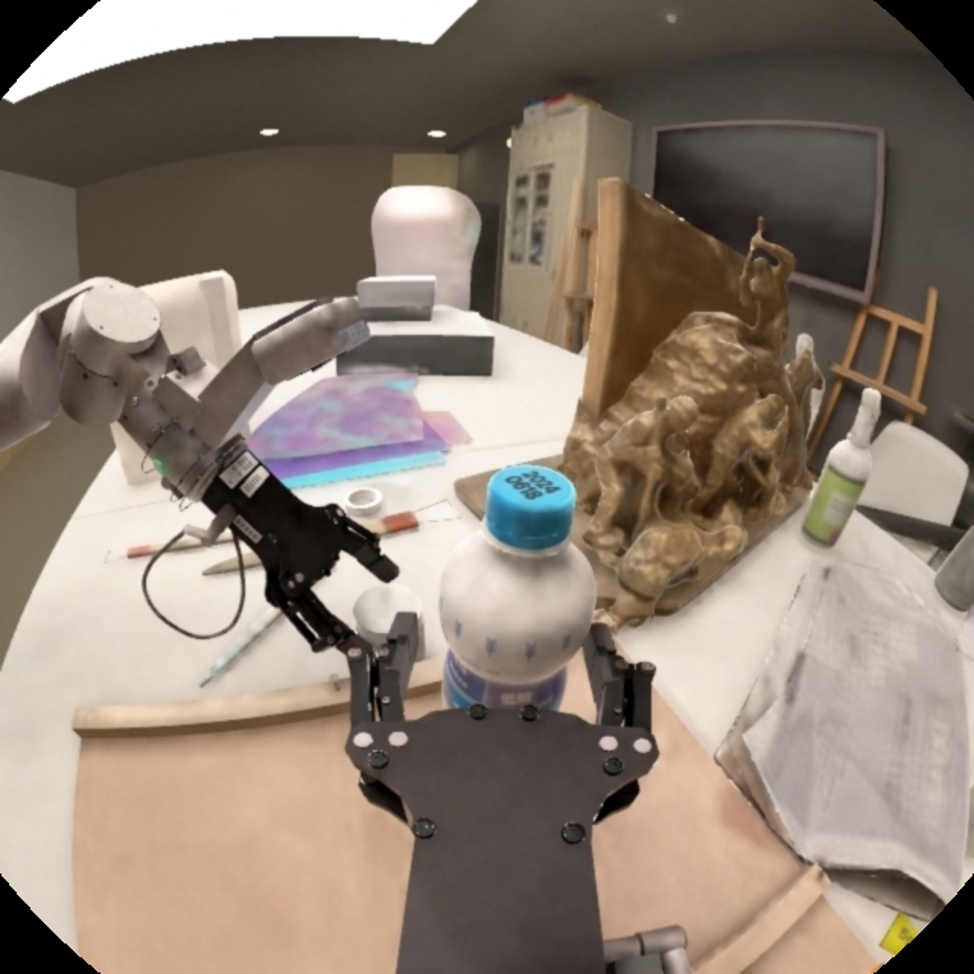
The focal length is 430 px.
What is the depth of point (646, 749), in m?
0.10
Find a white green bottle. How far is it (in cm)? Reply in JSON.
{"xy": [848, 486], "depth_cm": 40.1}
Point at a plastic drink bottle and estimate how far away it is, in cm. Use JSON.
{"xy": [495, 594], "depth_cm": 14.1}
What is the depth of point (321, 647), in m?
0.24
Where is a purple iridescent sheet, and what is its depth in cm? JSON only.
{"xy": [347, 405], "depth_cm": 74.8}
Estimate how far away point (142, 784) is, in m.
0.17
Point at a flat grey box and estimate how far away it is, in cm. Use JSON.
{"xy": [451, 344], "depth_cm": 92.4}
